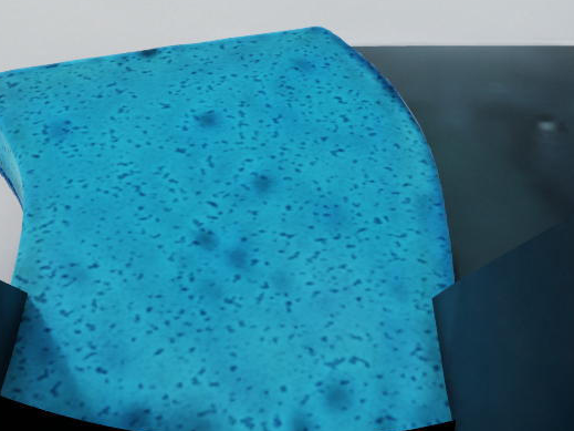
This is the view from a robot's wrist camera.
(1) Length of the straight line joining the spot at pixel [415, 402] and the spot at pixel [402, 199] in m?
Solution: Looks like 0.034 metres.
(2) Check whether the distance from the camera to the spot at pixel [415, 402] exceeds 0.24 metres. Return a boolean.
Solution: False
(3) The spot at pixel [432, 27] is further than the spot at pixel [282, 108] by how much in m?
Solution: I'd say 0.086 metres.
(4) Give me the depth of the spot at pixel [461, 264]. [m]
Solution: The camera is 0.146 metres from the spot at pixel [461, 264].
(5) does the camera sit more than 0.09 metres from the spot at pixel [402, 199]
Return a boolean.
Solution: True
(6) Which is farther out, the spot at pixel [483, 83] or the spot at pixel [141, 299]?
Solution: Probably the spot at pixel [483, 83].
